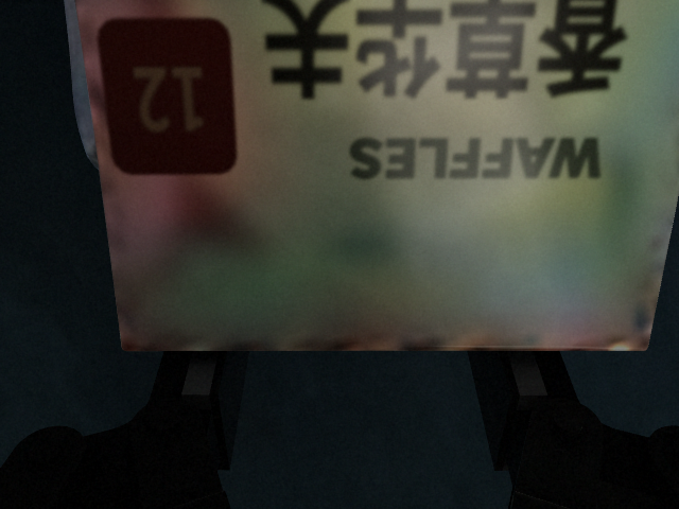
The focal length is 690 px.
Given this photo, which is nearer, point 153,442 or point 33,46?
point 153,442

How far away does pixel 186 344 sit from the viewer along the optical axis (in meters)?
0.124

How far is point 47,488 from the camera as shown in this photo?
0.107 metres

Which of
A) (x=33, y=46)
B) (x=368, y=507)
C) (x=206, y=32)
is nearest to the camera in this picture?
(x=206, y=32)

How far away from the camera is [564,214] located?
11.5 centimetres

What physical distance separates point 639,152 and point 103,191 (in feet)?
0.288

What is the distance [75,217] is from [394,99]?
0.220 m

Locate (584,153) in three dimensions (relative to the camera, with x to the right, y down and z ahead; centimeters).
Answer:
(4.0, -1.6, 11.1)

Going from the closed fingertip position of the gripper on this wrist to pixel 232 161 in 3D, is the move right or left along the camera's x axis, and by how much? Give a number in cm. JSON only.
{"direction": "left", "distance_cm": 2.2}

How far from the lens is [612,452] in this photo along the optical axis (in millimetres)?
118

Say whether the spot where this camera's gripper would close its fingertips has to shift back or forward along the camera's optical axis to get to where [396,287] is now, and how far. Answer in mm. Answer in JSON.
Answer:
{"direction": "back", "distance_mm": 36}

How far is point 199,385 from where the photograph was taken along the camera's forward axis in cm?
12.5

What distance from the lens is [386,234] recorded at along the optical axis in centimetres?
11.7

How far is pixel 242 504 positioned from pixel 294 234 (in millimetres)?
273

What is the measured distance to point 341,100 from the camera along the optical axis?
0.356ft

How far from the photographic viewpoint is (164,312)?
0.400 feet

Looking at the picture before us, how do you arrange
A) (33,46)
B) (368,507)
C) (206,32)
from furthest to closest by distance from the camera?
1. (368,507)
2. (33,46)
3. (206,32)

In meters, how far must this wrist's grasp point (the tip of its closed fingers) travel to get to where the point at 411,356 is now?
0.168

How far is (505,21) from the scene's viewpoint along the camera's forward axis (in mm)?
104

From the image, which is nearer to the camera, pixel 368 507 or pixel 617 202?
pixel 617 202

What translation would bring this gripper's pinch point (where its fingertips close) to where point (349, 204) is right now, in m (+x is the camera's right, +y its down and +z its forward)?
(-0.003, -0.022, -0.042)

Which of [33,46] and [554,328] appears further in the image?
[33,46]

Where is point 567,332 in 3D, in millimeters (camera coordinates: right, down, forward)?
(41, 14, 124)

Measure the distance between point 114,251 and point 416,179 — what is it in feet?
0.173

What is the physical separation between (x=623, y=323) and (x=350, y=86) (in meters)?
0.064

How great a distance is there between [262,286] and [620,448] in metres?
0.068

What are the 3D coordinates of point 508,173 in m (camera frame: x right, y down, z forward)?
(0.028, -0.013, 0.113)
